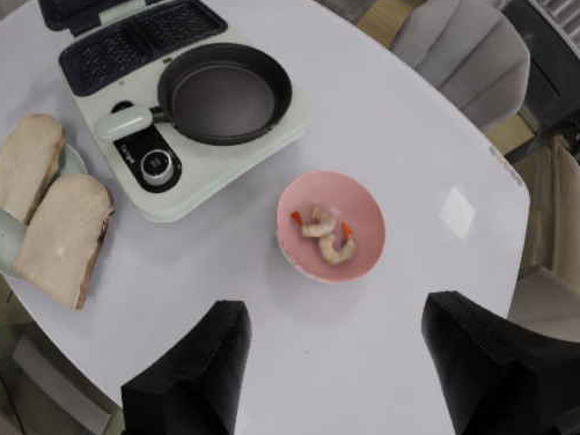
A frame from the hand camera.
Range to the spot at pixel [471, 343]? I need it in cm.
6.9
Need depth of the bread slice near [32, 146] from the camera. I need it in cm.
26.9
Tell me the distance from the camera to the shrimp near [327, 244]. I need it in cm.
34.5
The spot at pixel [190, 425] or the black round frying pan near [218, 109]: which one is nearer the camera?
spot at pixel [190, 425]
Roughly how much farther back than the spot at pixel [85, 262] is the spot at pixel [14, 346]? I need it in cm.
25.6
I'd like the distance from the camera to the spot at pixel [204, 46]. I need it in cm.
33.4
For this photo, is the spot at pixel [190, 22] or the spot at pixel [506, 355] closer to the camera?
spot at pixel [506, 355]
